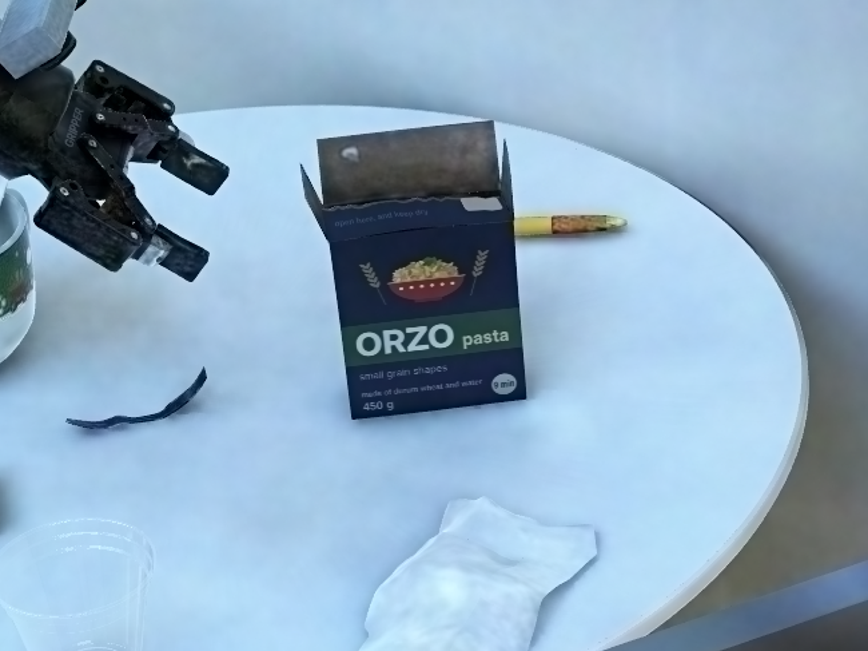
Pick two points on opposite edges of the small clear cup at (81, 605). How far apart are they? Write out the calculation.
Physical size ≈ 8.6 cm
Edges: (21, 641), (155, 563)
Apparent size = sqrt((155 - 21)^2 + (641 - 563)^2) = 155 px
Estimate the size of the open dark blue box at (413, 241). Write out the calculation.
Physical size ≈ 17.4 cm
Edges: (400, 129), (433, 410)
Apparent size = sqrt((433 - 400)^2 + (410 - 129)^2) = 283 px
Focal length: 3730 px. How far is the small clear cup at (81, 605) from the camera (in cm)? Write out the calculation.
Distance = focal length * physical size / apparent size = 3730 * 8.6 / 155 = 207.0 cm
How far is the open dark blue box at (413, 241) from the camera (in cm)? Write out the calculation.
Distance = focal length * physical size / apparent size = 3730 * 17.4 / 283 = 229.3 cm
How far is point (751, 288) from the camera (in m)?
2.364
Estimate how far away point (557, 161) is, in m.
2.526
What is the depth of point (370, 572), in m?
2.150
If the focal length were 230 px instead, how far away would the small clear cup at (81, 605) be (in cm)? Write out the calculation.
Distance = focal length * physical size / apparent size = 230 * 8.6 / 155 = 12.8 cm
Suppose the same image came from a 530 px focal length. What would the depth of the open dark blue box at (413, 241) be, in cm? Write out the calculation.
Distance = focal length * physical size / apparent size = 530 * 17.4 / 283 = 32.6 cm
